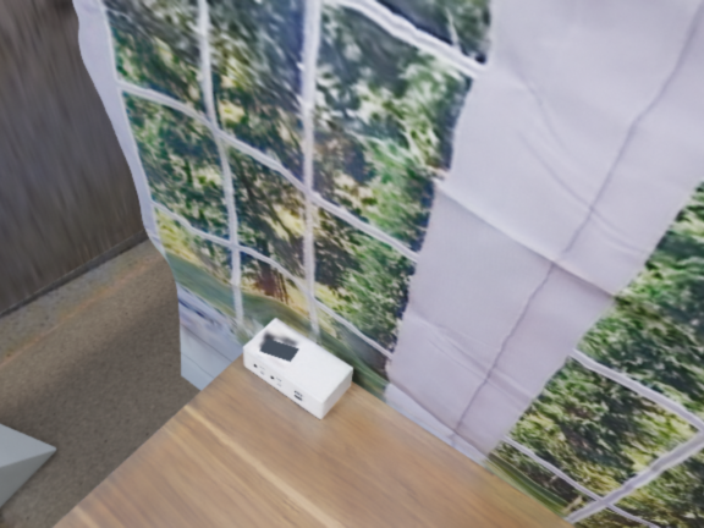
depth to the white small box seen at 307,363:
30.6 inches.
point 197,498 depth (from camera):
27.1 inches.
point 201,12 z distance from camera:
19.9 inches.
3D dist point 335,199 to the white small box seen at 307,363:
11.9 inches.
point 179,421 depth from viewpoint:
29.7 inches.
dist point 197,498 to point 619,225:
22.2 inches.
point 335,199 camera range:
21.7 inches.
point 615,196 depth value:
14.5 inches.
